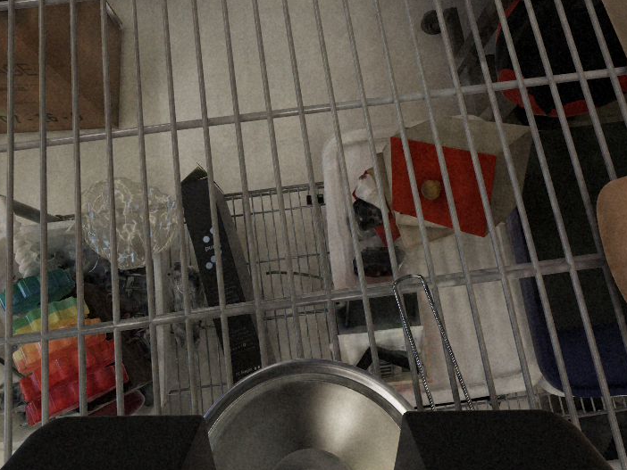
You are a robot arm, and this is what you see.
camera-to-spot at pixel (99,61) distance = 0.944 meters
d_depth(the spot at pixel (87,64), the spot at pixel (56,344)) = 0.332 meters
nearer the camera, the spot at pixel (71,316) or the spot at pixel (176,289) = The spot at pixel (71,316)
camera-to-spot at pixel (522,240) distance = 0.624 meters
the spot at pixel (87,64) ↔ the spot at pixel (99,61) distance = 0.060 meters
